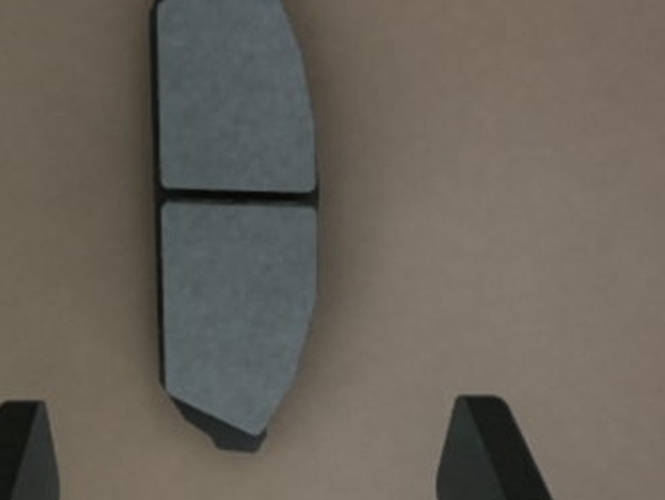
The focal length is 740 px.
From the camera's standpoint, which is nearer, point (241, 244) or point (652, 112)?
point (241, 244)

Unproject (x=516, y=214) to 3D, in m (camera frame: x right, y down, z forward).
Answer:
(0.042, -0.008, 0.181)

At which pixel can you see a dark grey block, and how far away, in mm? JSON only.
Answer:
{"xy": [227, 234], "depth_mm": 157}

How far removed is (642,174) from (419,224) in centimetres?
5.1

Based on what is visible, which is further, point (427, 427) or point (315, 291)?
point (427, 427)

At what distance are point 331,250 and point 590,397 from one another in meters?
0.074

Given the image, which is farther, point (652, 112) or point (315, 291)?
point (652, 112)

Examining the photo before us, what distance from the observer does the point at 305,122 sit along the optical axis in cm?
15.6

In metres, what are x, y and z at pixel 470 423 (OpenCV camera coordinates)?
(0.018, 0.023, 0.102)

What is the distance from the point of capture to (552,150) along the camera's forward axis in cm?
18.0

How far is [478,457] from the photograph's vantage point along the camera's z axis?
0.323ft

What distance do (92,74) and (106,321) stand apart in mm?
57

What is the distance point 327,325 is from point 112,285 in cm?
5.3

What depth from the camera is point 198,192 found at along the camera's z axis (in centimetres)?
16.6

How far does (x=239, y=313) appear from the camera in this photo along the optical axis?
15.9 cm

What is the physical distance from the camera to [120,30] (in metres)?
0.164

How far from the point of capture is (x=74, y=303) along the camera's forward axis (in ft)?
0.559

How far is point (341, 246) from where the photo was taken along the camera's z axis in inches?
6.96
